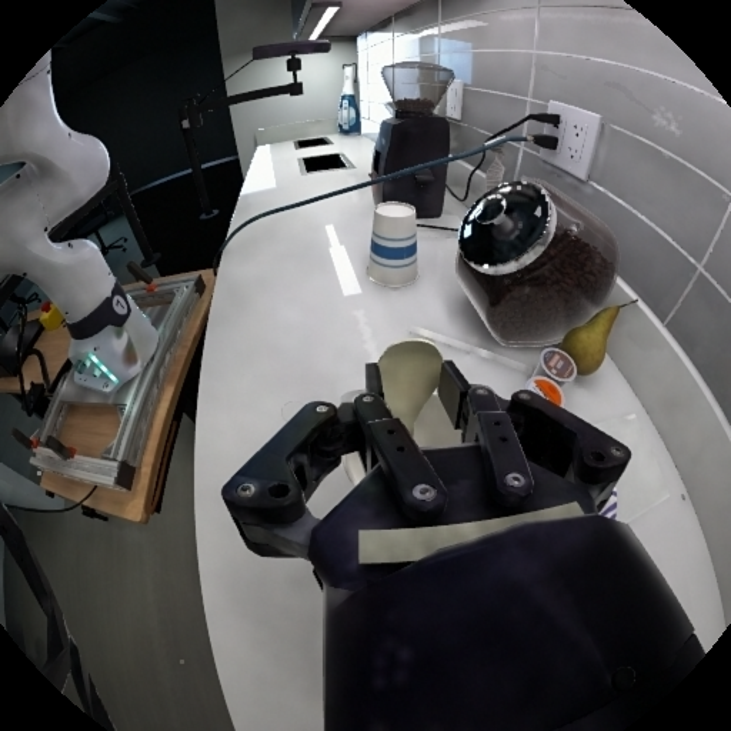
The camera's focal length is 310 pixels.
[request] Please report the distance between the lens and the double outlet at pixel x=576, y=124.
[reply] Approximately 287 mm.
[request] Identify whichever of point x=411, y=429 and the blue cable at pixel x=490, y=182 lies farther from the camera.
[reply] The blue cable at pixel x=490, y=182.
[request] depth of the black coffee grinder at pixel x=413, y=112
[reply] Approximately 435 mm.
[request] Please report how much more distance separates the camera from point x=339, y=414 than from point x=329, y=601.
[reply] Approximately 74 mm.
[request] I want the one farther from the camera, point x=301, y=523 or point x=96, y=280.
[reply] Point x=96, y=280.
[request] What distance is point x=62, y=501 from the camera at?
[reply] Approximately 937 mm.
